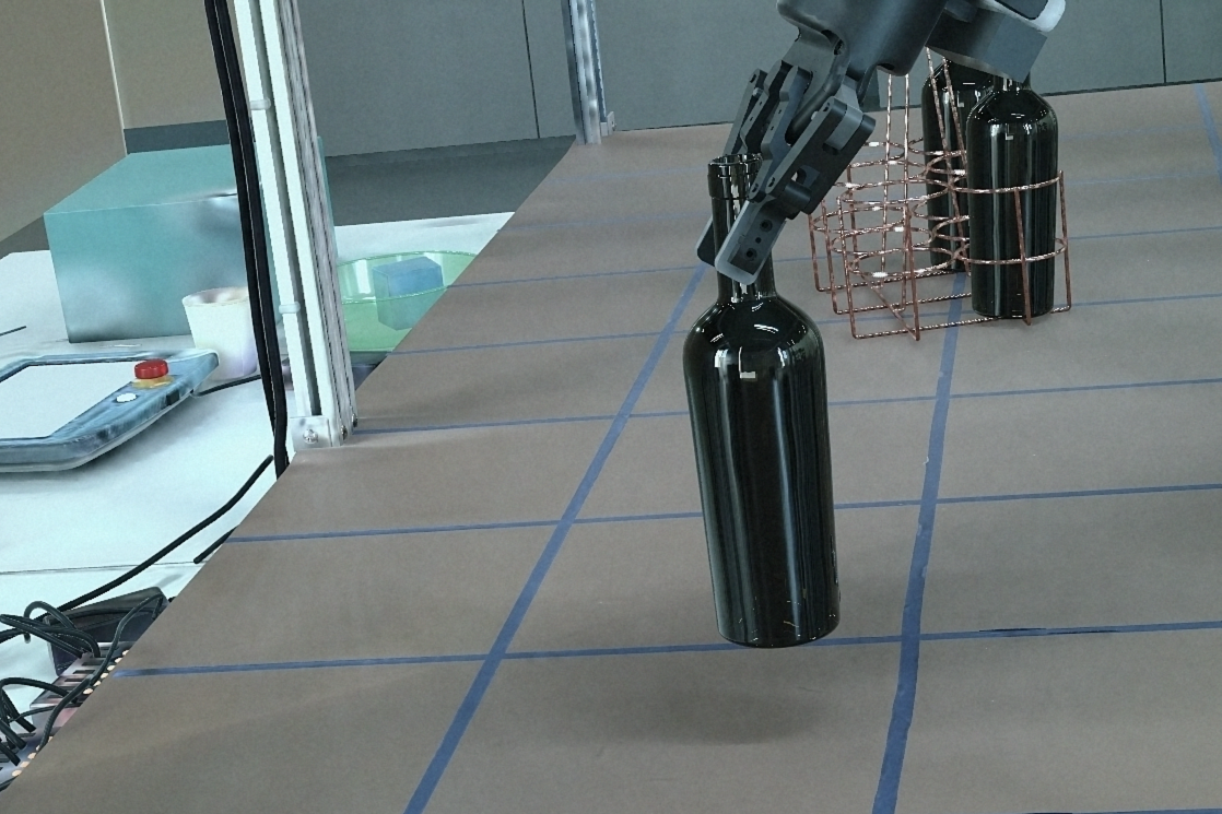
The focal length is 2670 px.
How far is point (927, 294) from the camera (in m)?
2.258
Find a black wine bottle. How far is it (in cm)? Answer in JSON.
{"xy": [768, 551], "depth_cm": 134.8}
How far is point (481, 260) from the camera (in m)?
2.604
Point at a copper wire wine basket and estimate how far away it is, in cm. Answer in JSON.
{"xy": [948, 221], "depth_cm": 224.6}
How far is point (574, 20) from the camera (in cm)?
310.6
